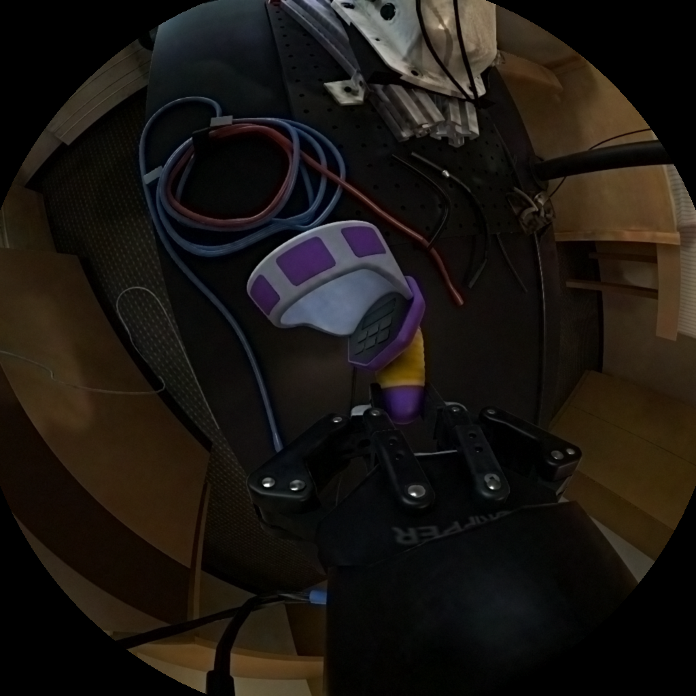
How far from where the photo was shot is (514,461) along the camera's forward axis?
98mm

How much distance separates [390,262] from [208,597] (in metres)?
1.798

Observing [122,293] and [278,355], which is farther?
[122,293]

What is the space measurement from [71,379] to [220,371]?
561mm

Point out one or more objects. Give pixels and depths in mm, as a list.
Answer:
- cord (482, 215): 255 mm
- toy (383, 302): 173 mm

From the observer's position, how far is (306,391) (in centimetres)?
26.3

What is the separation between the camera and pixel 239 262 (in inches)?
8.46

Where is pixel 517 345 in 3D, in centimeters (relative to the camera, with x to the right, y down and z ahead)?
(27.5, -0.4, 35.6)

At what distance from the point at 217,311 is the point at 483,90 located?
392mm

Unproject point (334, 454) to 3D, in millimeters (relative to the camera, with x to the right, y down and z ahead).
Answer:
(-7, 51, 115)

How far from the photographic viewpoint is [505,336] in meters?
0.341

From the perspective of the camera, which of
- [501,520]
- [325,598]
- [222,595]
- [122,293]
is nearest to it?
[501,520]

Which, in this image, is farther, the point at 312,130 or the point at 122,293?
the point at 122,293

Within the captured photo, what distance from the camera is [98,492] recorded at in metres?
0.285

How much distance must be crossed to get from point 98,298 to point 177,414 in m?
0.530

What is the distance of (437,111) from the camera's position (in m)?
0.177

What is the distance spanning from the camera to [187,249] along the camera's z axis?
18.4cm

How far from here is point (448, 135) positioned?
0.701ft
